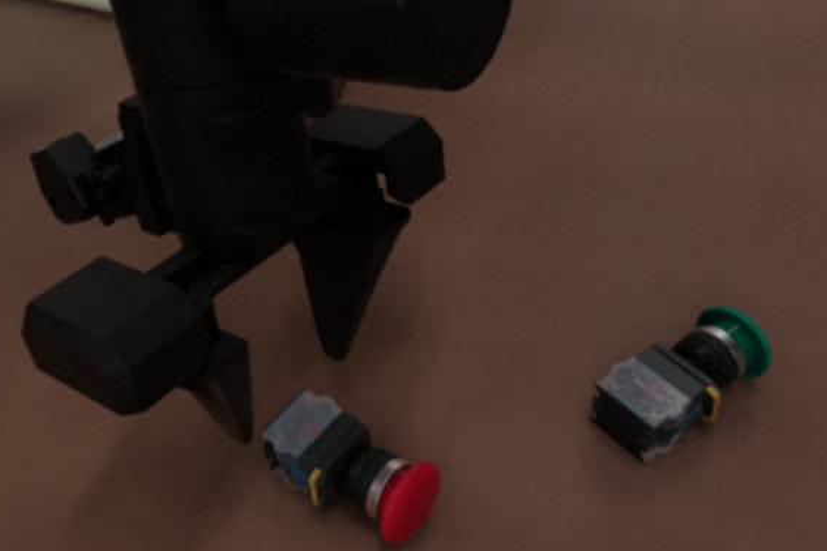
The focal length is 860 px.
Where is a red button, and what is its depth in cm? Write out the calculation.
Location: (376, 481)
Endpoints: (271, 420), (425, 518)
Span in pixels = sqrt((425 - 271)**2 + (518 - 420)**2) = 183 px
True span ~ 8.3 cm
Depth = focal length * true span / span in pixels = 860 * 8.3 / 183 = 39.0 cm
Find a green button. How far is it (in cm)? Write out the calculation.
Location: (669, 406)
Endpoints: (604, 431), (762, 331)
Span in pixels = sqrt((762 - 604)**2 + (431 - 331)**2) = 187 px
True span ~ 8.3 cm
Depth = focal length * true span / span in pixels = 860 * 8.3 / 187 = 38.2 cm
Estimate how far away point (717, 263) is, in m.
0.472
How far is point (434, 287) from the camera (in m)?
0.487
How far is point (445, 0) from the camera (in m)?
0.217
